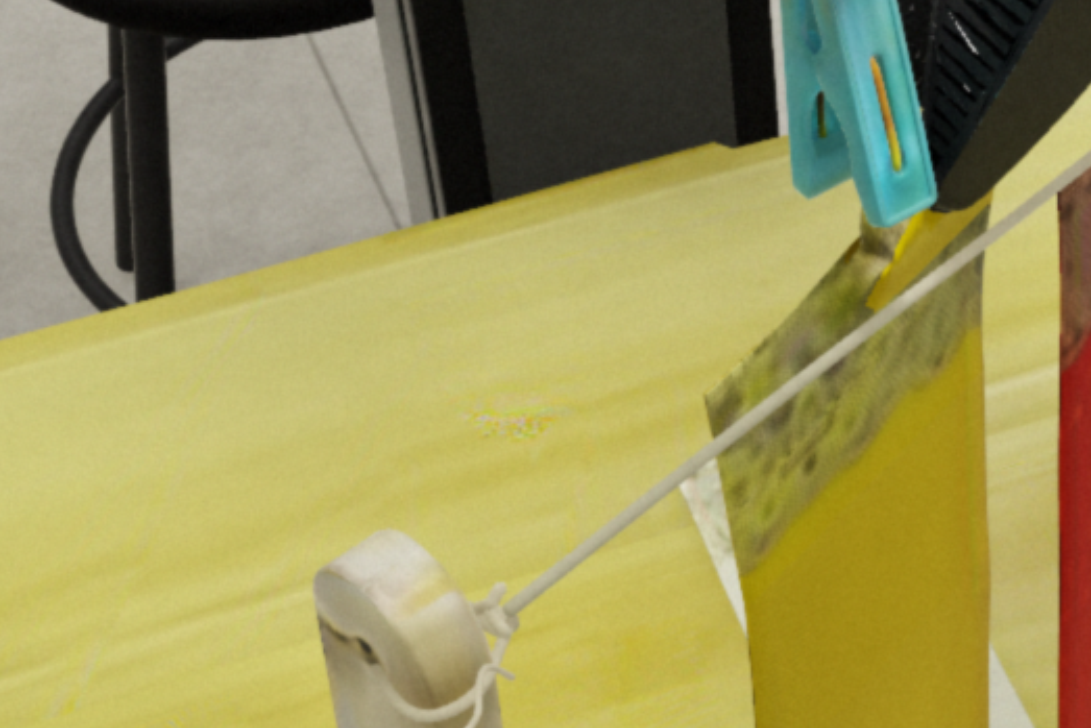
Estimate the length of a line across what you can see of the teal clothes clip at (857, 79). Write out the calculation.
Actual size ≈ 2.1 cm
Edge pixels: (786, 94), (911, 68)
Size in pixels = √((911 - 786)² + (94 - 68)²) = 128 px
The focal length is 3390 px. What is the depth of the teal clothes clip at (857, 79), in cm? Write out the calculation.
Depth = focal length · actual size / size in pixels = 3390 · 2.1 / 128 = 55.6 cm
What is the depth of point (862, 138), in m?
0.522
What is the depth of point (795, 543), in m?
0.575
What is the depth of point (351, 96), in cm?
232.6
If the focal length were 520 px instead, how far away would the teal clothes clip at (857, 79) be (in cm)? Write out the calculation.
Depth = focal length · actual size / size in pixels = 520 · 2.1 / 128 = 8.5 cm
